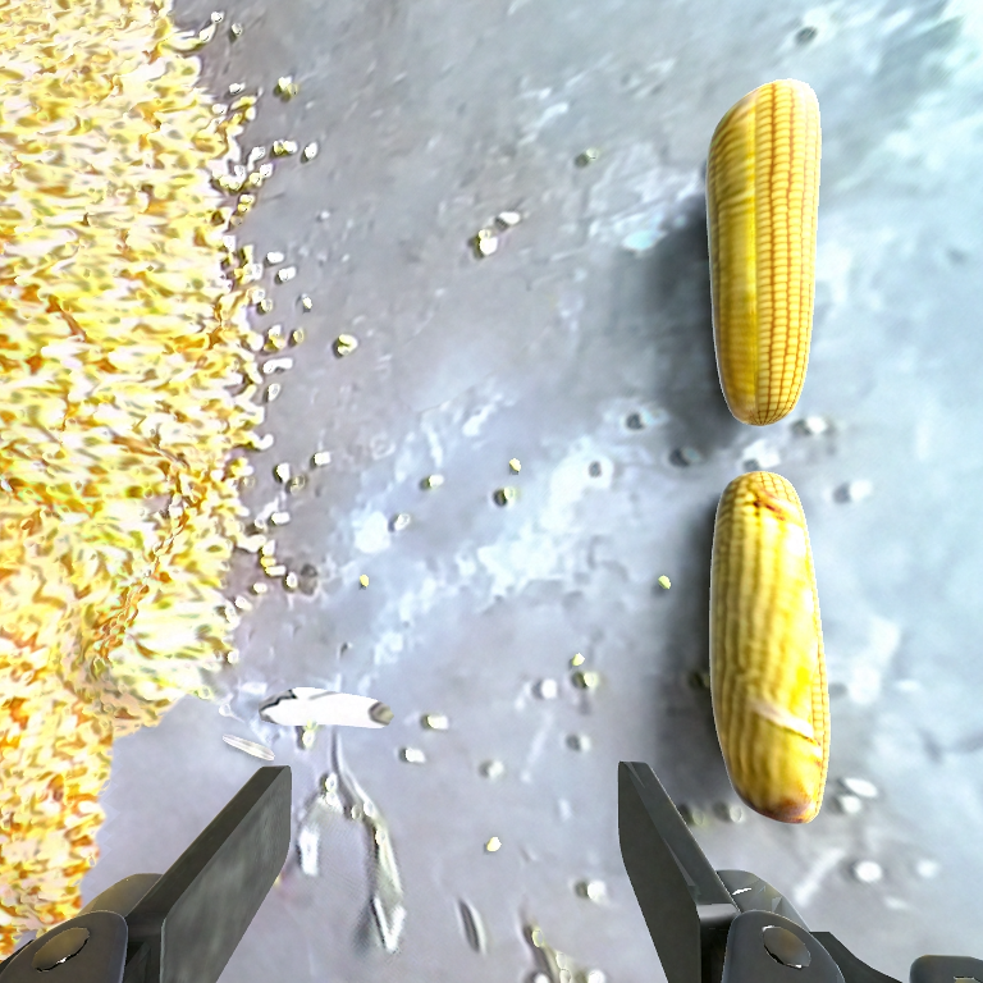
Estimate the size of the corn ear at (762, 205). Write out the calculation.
Real size: about 19.0 cm
Opposite edges: (762, 84), (762, 426)
Apparent size = 426 - 84 = 342 px
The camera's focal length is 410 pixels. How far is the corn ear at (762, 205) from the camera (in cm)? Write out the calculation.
Depth = focal length * real size / apparent size = 410 * 19.0 / 342 = 22.8 cm
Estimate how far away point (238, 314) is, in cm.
34.5
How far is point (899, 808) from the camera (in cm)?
25.5
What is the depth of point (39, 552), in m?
0.332
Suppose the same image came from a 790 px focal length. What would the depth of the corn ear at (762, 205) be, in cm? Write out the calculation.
Depth = focal length * real size / apparent size = 790 * 19.0 / 342 = 43.9 cm
